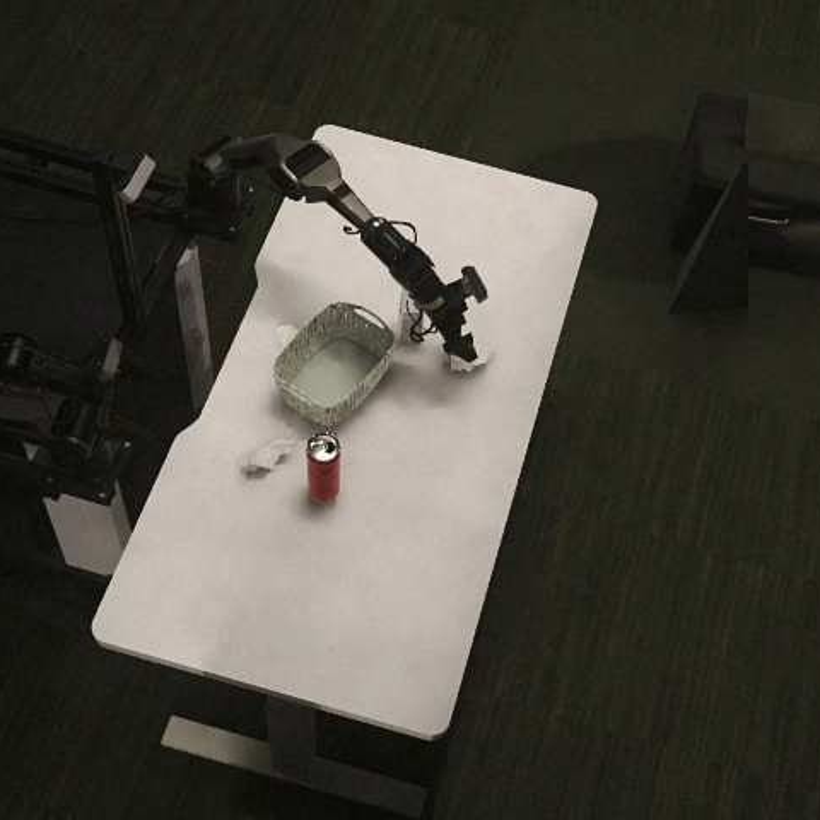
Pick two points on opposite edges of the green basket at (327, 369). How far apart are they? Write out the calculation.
Physical span ≈ 16.8 cm
Opposite edges: (301, 328), (368, 394)
Span in pixels = √((368 - 301)² + (394 - 328)²) = 94 px
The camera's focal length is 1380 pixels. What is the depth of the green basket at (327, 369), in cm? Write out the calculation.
Distance from the camera = focal length × physical span / span in pixels = 1380 × 16.8 / 94 = 246.6 cm
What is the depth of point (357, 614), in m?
2.28
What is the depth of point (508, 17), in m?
4.16
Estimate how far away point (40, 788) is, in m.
2.81
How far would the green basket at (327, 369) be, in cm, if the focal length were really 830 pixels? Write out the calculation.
Distance from the camera = focal length × physical span / span in pixels = 830 × 16.8 / 94 = 148.3 cm
